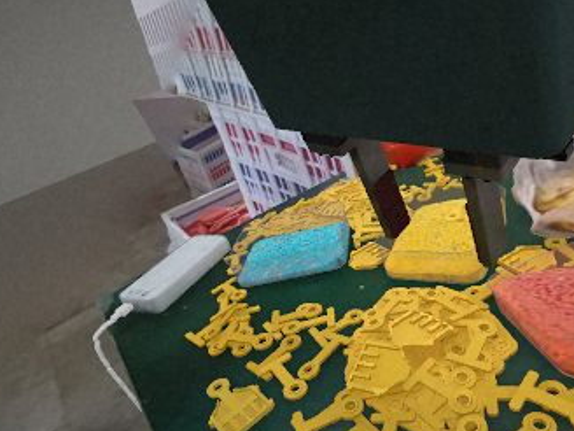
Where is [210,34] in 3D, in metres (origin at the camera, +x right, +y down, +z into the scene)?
(-0.167, -0.406, 1.062)

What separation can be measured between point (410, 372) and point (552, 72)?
281 millimetres

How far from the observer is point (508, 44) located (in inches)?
4.89

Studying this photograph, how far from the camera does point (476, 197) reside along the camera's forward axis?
0.19 metres

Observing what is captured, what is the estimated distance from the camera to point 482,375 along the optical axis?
329 mm

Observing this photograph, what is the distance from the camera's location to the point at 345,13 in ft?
0.52

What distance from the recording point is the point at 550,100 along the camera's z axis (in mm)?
130

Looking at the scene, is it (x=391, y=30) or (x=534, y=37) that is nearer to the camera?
(x=534, y=37)

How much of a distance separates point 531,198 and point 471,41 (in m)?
0.40

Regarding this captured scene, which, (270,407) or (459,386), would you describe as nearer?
(459,386)

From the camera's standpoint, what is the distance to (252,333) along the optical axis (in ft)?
1.56

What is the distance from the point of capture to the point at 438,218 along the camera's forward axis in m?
0.52

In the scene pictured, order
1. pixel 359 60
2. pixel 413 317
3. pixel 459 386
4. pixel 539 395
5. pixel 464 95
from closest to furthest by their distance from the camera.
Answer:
pixel 464 95
pixel 359 60
pixel 539 395
pixel 459 386
pixel 413 317

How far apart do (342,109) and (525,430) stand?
0.24 metres

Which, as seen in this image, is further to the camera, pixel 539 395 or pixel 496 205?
pixel 539 395

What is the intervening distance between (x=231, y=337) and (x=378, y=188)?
0.933 feet

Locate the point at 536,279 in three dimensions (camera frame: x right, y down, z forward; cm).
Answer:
(21.5, 5.5, 37.7)

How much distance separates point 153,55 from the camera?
139.0cm

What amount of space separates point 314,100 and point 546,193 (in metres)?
0.38

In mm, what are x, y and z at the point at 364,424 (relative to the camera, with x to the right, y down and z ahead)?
(57, 151, 330)

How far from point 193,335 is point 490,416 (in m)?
0.32

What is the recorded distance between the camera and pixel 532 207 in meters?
0.47

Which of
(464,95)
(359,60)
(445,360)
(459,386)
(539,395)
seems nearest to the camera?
(464,95)
